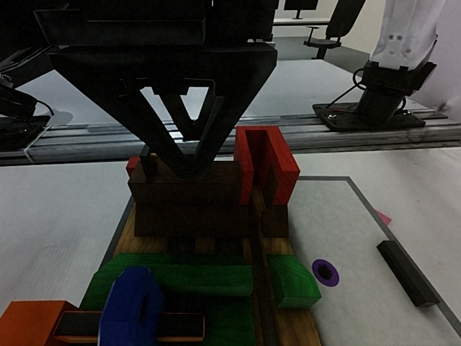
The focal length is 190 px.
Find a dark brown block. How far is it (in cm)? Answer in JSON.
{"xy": [229, 196], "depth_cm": 13.5}
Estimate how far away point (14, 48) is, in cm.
7.5
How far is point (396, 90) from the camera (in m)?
0.344
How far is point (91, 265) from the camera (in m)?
0.204
